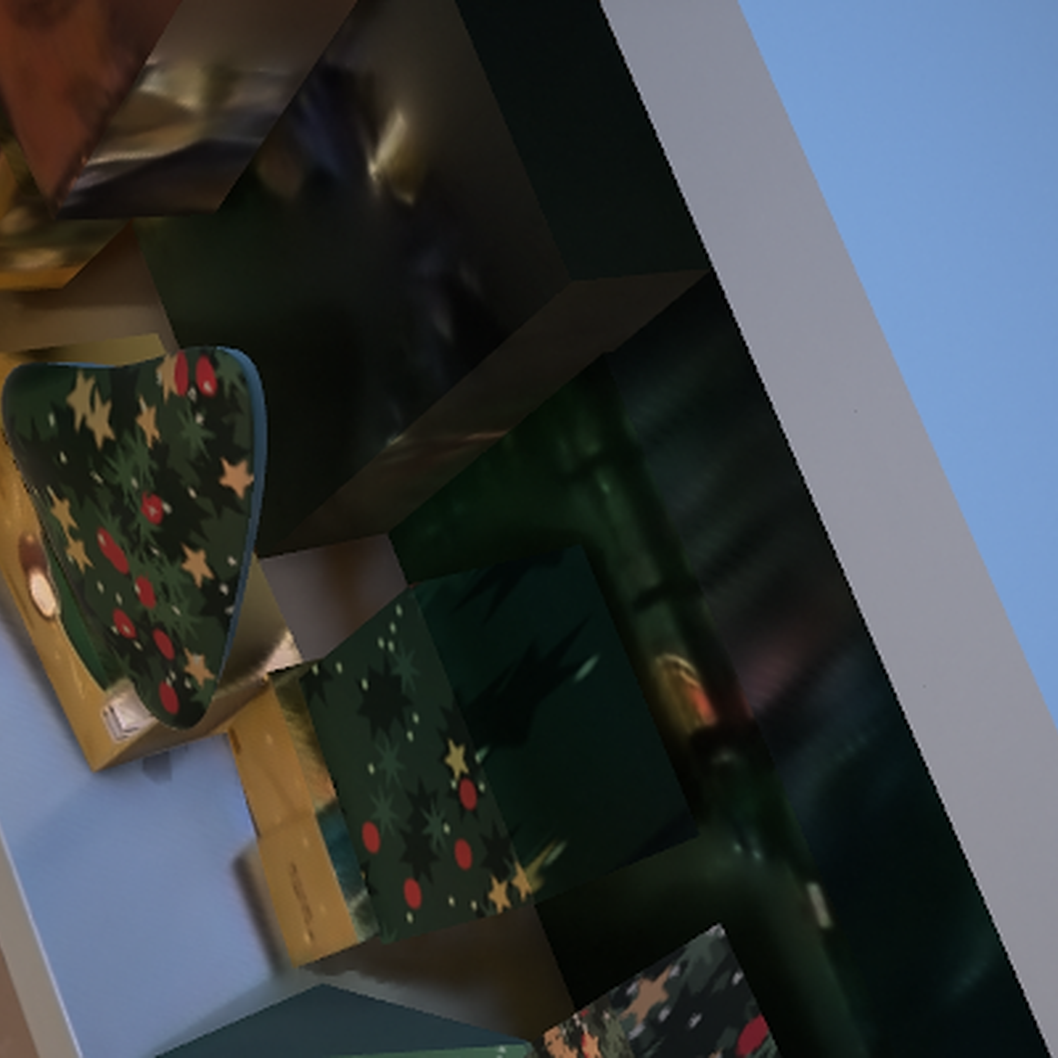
Q: What is the width of the display box @ (435,720)? Report lengths in inches. Round it.
A: 6
Q: Give me the range from the camera to the display box @ (435,720). Report lengths in inches. Round it.
A: 25
